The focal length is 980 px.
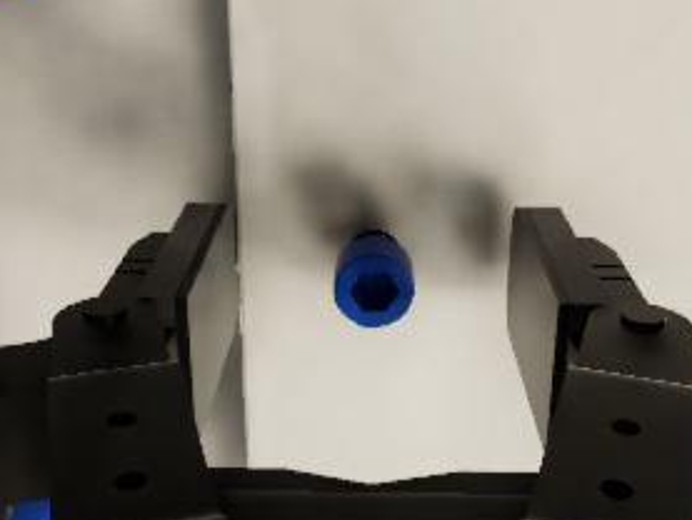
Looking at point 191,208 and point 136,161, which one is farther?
point 136,161

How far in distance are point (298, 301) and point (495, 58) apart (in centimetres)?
5.3

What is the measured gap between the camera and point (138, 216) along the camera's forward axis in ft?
0.582

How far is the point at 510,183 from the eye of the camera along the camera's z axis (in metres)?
0.159

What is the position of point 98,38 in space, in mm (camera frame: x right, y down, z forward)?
(-42, -38, 165)

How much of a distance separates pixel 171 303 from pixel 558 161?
0.230 feet

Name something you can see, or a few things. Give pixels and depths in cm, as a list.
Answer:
- small blue bolt (373, 298): 15.6 cm

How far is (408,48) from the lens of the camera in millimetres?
151

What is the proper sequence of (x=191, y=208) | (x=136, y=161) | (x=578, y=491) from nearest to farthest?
1. (x=578, y=491)
2. (x=191, y=208)
3. (x=136, y=161)

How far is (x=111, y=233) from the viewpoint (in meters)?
0.179

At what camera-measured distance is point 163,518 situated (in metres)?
0.072

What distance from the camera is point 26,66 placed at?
16.7 cm

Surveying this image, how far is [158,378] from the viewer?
9.1 cm

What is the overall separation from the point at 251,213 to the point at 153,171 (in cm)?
2.3

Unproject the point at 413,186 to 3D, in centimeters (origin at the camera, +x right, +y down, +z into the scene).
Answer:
(1.1, -1.2, 16.0)

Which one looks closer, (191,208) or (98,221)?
(191,208)

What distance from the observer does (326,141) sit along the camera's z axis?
15.7 cm

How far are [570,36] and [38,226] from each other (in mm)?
100
